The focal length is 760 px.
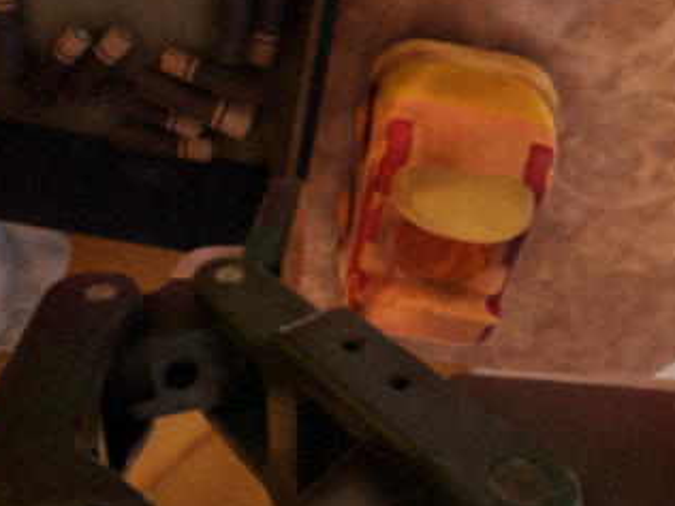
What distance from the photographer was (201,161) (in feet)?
1.11

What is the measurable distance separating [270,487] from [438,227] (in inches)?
7.34

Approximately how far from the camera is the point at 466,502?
0.242ft

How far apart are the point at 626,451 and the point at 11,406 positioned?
71mm

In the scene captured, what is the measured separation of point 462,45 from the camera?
12.23 inches

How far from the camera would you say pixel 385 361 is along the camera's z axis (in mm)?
91

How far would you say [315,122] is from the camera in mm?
280

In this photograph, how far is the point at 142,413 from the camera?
4.64 inches

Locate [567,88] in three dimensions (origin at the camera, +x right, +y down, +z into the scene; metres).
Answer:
(0.099, -0.072, 0.320)

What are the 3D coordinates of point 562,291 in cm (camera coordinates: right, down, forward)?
(11.5, 1.8, 38.8)

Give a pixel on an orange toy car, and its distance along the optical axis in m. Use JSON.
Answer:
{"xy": [417, 174], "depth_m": 0.284}

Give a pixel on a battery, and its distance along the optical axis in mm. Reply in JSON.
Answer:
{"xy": [73, 80], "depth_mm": 316}

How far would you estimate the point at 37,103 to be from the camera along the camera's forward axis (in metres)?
0.33

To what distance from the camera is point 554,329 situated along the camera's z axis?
15.93 inches
